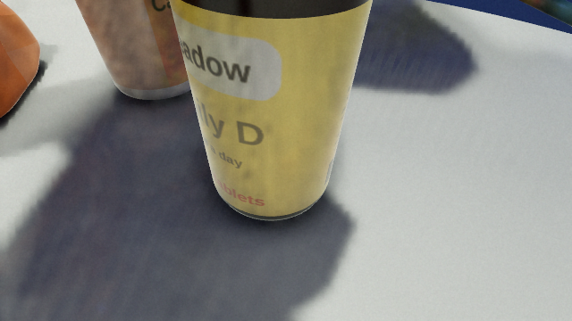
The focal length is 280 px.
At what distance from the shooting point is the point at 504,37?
0.756 feet

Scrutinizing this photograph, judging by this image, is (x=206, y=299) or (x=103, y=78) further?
(x=103, y=78)

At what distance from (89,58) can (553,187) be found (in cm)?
26.3

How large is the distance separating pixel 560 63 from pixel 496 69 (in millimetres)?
55

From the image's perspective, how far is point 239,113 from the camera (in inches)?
2.65

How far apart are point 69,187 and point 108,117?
0.147ft

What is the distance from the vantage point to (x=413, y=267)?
3.81 inches

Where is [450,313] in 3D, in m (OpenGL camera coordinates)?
(0.051, -0.047, -0.087)

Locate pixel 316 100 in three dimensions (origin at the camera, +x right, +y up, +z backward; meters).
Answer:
(0.007, 0.014, -0.067)

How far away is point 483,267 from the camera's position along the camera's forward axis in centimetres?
9.7

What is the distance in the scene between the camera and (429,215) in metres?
0.111

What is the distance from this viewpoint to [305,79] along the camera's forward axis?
61 mm

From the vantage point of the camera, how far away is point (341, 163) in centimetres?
12.8

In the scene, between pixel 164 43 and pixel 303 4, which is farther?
pixel 164 43

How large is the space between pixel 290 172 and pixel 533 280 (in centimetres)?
9.1

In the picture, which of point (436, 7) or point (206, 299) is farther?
point (436, 7)

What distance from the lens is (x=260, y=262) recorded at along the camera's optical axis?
9.6cm

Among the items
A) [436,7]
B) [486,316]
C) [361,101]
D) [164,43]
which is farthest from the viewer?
[436,7]

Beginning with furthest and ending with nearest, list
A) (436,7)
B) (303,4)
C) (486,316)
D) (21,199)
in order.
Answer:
(436,7) → (21,199) → (486,316) → (303,4)

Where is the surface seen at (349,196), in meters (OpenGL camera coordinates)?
(0.026, -0.015, -0.116)

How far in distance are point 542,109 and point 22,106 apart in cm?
28.7

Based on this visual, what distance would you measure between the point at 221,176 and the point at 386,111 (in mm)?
104

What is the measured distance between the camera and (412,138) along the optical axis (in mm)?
142
